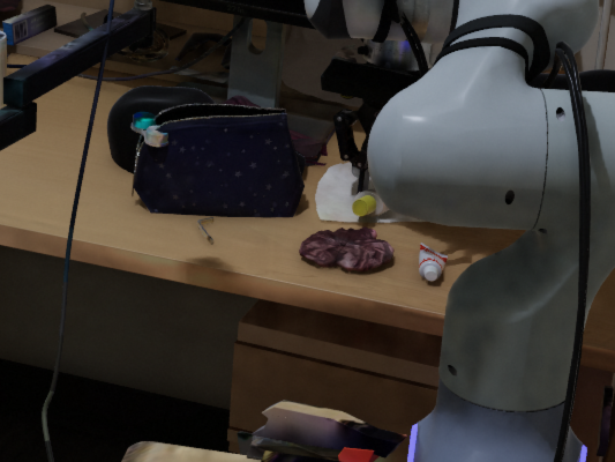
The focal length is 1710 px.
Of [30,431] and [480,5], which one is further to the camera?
[30,431]

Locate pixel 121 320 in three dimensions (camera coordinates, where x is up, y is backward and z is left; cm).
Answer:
(-15.4, -294.6, 32.0)

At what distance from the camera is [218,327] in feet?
9.493

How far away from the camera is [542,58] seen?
53.17 inches

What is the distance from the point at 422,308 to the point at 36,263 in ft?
4.074

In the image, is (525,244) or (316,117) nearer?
(525,244)

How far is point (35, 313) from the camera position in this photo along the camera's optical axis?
9.820ft

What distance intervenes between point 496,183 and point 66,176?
3.130 ft

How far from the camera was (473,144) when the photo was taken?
127.6cm

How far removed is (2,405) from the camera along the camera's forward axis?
10.111 ft

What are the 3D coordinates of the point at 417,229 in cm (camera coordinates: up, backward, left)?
(0.2, -205.9, -13.2)

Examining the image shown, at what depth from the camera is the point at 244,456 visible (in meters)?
1.629

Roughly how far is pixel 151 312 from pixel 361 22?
3.788 ft

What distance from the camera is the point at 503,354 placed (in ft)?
4.399

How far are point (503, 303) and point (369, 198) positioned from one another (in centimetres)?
72.9

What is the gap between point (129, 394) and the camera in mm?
2992

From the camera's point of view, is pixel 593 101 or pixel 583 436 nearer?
pixel 593 101

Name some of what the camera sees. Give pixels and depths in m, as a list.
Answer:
- dark blue pouch (215, 157): 2.021 m
- purple scrunchie (343, 246): 1.961 m
